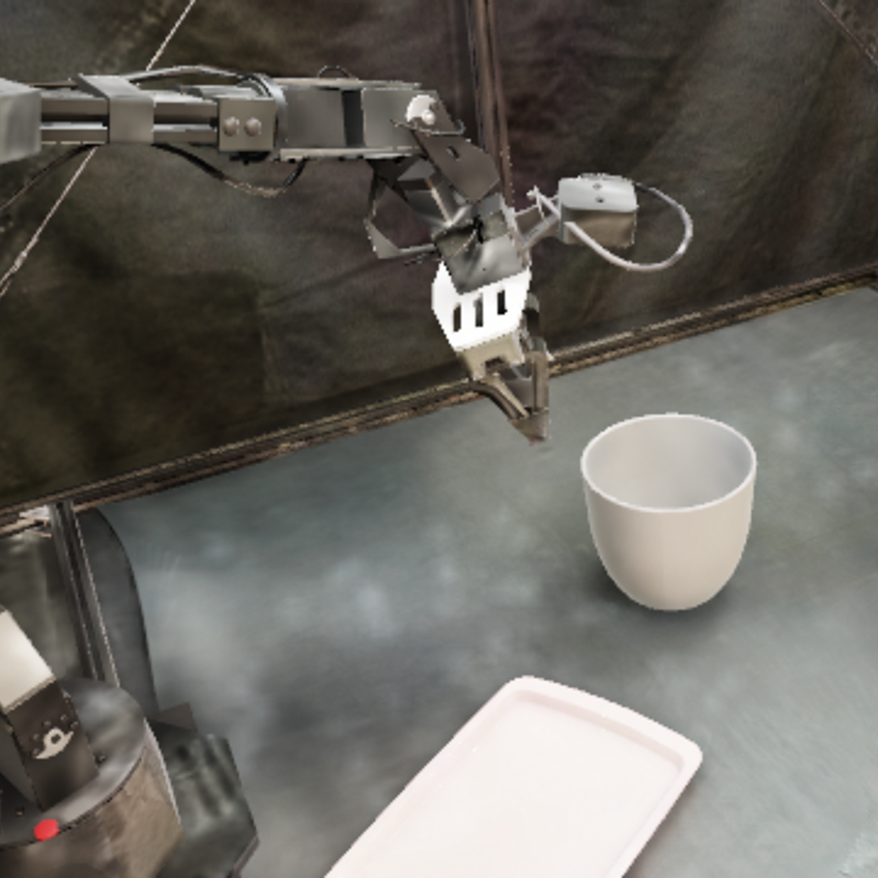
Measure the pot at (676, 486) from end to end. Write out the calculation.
Real span: about 14.7 cm
Edge pixels: (668, 414), (668, 609)
Apparent span = 609 - 414 = 195 px
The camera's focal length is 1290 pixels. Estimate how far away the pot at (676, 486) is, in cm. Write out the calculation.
Depth = focal length * real span / apparent span = 1290 * 14.7 / 195 = 97.2 cm
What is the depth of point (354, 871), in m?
0.762
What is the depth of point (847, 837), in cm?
76.8
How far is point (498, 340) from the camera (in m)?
0.763
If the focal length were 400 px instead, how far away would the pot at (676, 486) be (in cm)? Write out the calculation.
Depth = focal length * real span / apparent span = 400 * 14.7 / 195 = 30.2 cm
